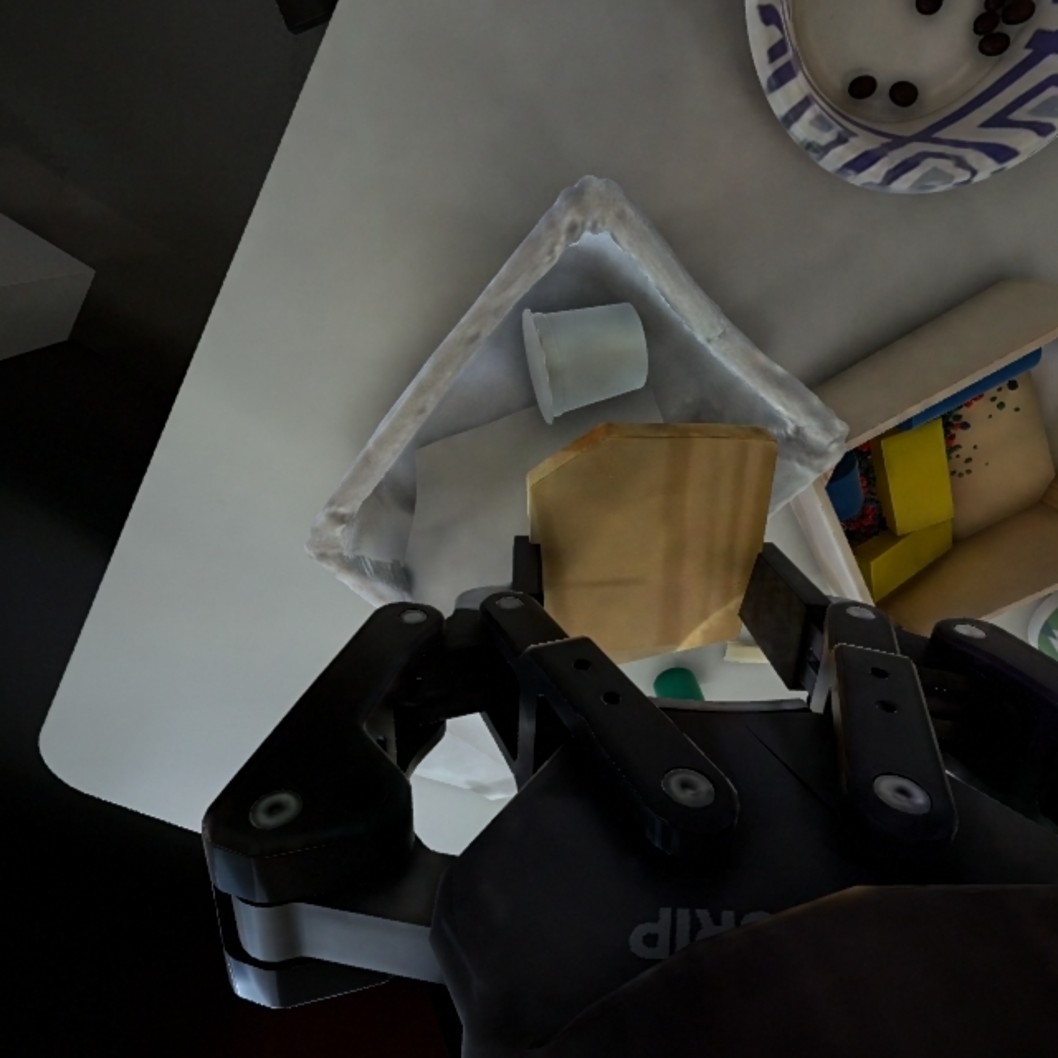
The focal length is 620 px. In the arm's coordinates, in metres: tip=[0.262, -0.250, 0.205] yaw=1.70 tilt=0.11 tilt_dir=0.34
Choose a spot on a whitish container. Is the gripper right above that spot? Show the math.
Whitish container: pixel (614, 346)
Spot straight below the gripper: (583, 422)
Gap right in the picture ≈ 0.007 m
Gap up in the picture ≈ 0.039 m
Picture right, in the arm's axes = (cos(yaw), sin(yaw)) = (cos(1.70), sin(1.70)) = (-0.129, 0.992)
Picture up, in the arm's axes = (-sin(yaw), cos(yaw)) = (-0.992, -0.129)
Move = gap right * picture right + gap up * picture up = 0.007 * (-0.129, 0.992) + 0.039 * (-0.992, -0.129) = (-0.040, 0.002) m
Target = tip + move = (0.262, -0.250) + (-0.040, 0.002) = (0.222, -0.248) m
Length of the move = sqrt((-0.040)^2 + 0.002^2) = 0.040 m
Lined up (within 0.02 m)? 0.040 >= 0.02, so no
